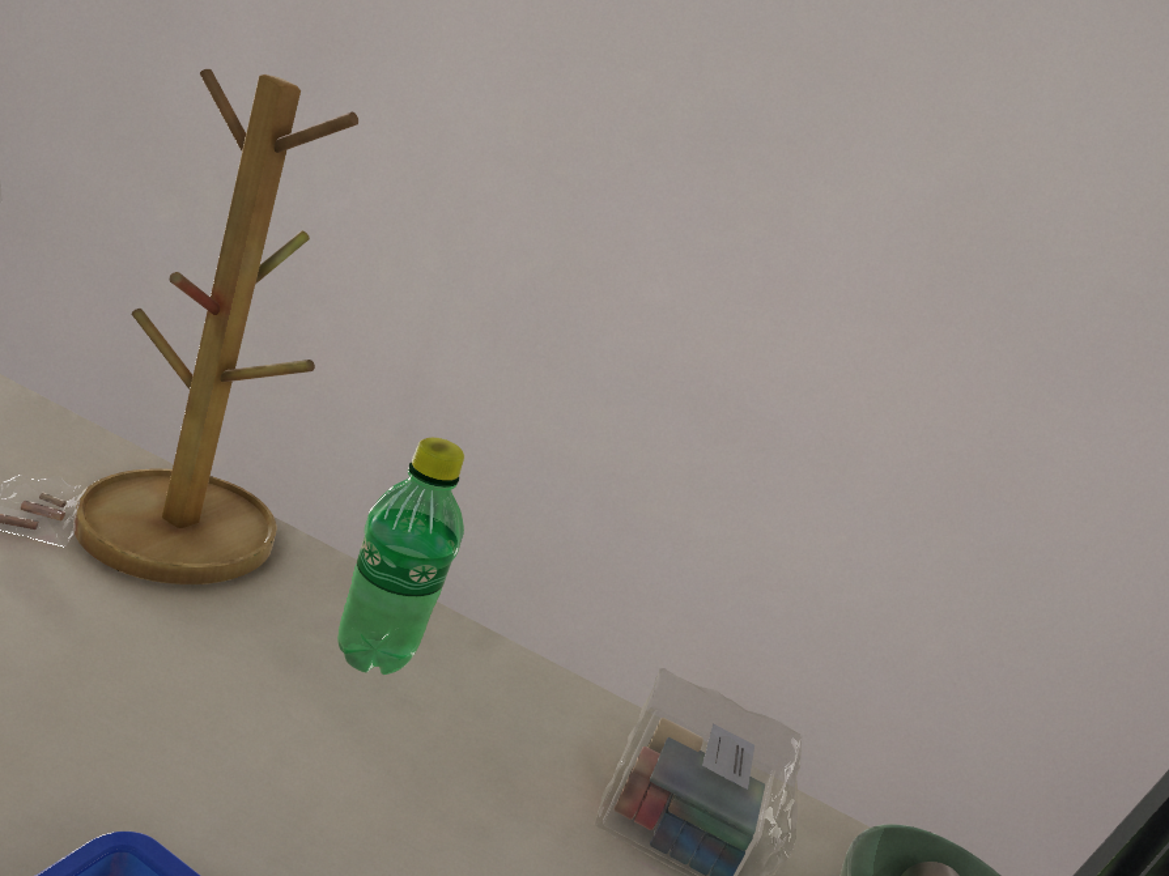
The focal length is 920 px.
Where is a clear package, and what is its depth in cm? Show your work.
Location: (708, 796)
Opposite edges: (625, 748), (796, 828)
Apparent size = √((796 − 625)² + (828 − 748)²) = 189 px
Real size ≈ 12.1 cm
Depth = focal length × real size ÷ apparent size = 920 × 12.1 ÷ 189 = 58.9 cm
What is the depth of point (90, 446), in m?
0.72
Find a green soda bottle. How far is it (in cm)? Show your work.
Location: (391, 590)
Opposite edges: (358, 557), (443, 585)
Apparent size = √((443 − 358)² + (585 − 557)²) = 89 px
Real size ≈ 5.6 cm
Depth = focal length × real size ÷ apparent size = 920 × 5.6 ÷ 89 = 57.9 cm
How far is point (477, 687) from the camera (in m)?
0.64
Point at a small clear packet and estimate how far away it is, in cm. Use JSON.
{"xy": [55, 500], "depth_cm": 62.1}
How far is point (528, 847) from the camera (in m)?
0.53
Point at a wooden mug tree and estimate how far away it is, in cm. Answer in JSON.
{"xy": [204, 521], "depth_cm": 67.2}
